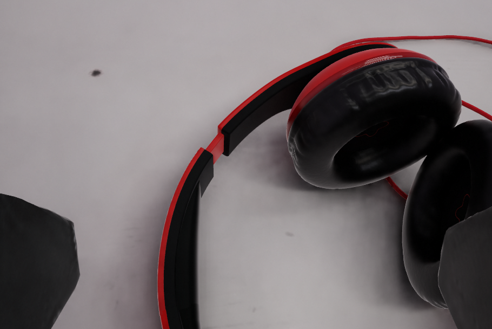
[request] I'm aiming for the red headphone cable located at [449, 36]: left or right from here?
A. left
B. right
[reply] B. right
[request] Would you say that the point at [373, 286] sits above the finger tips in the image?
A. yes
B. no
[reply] B. no
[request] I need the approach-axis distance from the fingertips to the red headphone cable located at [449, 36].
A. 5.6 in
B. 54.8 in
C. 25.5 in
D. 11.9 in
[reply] D. 11.9 in
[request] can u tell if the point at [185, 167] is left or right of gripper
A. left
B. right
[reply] A. left
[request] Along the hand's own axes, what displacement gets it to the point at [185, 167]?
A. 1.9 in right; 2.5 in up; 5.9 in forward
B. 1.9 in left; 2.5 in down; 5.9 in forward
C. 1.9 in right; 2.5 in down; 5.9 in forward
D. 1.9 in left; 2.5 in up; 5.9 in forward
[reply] B. 1.9 in left; 2.5 in down; 5.9 in forward
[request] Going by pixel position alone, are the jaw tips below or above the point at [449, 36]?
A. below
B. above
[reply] A. below
